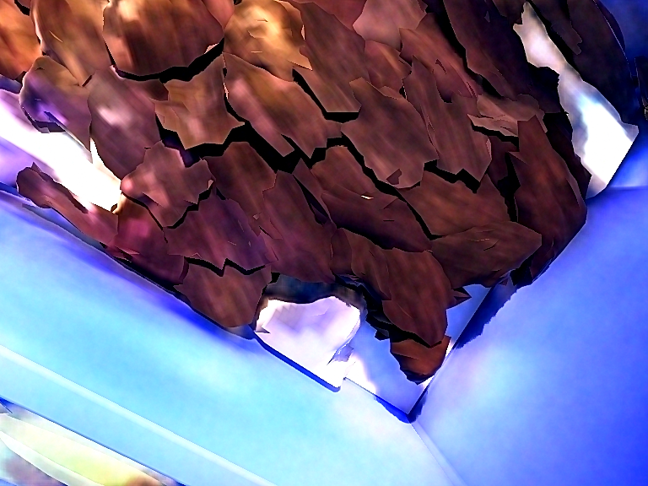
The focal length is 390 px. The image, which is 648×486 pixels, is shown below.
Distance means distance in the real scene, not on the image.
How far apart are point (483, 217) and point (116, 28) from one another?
269 mm

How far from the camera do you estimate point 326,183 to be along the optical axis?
0.862 feet

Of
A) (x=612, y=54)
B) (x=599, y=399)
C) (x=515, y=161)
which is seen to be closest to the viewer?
(x=599, y=399)

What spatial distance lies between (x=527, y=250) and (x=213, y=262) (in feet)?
0.75

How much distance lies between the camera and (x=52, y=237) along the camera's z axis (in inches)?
8.84

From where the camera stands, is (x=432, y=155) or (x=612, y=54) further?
(x=612, y=54)

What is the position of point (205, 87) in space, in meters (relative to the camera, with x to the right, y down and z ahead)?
(-0.076, -0.100, 0.251)

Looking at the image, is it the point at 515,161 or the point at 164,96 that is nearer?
the point at 164,96

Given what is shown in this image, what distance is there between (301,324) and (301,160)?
114 millimetres

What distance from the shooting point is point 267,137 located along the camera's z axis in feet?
0.80

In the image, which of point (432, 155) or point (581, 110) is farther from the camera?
point (581, 110)

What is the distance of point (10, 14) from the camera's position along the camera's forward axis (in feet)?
0.74

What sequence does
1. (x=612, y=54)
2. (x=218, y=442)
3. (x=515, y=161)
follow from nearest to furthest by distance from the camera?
1. (x=218, y=442)
2. (x=515, y=161)
3. (x=612, y=54)

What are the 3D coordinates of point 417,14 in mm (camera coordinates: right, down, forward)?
(63, -153, 261)

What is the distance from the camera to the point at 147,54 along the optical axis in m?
0.23

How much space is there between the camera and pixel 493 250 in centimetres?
28.4

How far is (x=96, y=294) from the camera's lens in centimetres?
19.7

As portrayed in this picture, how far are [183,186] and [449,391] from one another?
10.63 inches

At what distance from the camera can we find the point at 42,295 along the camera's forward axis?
0.17 meters

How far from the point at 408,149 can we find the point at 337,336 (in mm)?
140

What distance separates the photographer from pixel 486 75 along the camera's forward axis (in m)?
0.27

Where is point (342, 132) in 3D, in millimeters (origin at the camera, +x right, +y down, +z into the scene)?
(12, -75, 262)

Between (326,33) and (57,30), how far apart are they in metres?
0.16
